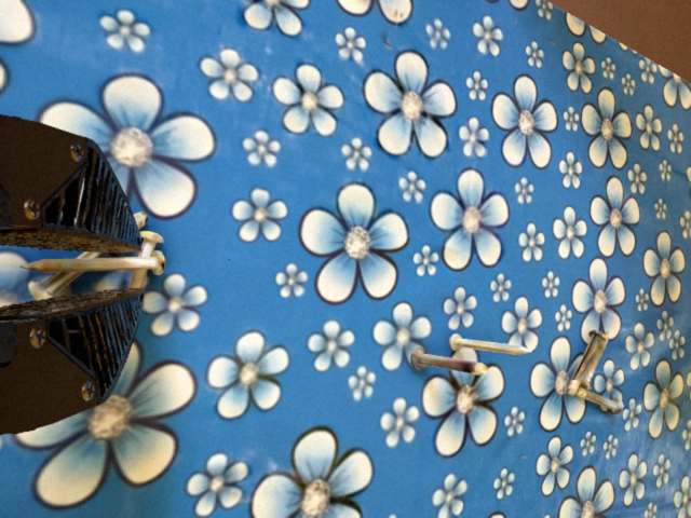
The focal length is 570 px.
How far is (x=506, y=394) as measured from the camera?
0.336m

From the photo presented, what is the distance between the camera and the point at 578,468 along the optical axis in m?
0.375

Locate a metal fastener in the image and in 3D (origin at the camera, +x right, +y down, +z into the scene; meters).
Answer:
(91, 266), at (-0.087, 0.002, 0.195)

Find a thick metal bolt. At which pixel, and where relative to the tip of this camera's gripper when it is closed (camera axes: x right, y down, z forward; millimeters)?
(576,383), offset (221, 76, 169)

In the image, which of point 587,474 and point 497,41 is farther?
point 587,474

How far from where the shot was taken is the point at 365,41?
282 millimetres

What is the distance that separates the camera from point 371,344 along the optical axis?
279mm

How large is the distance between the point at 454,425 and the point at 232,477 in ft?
0.422

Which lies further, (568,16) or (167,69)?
(568,16)

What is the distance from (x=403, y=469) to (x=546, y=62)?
26.4 cm

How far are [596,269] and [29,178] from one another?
36.1 cm

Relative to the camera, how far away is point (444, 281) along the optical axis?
0.309 meters

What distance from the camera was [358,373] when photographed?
0.274 meters

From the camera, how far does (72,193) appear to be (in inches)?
5.67

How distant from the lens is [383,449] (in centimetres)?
28.2

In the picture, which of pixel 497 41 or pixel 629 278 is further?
pixel 629 278

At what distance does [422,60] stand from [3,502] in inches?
10.48

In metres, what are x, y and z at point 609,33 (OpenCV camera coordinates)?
(0.803, -0.685, 1.745)

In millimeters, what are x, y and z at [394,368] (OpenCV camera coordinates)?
(25, 55, 287)
